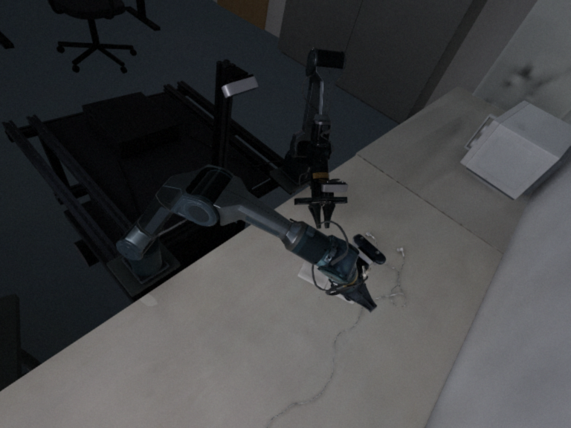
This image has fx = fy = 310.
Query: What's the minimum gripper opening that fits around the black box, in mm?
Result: 246 millimetres
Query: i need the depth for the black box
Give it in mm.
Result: 1096 millimetres
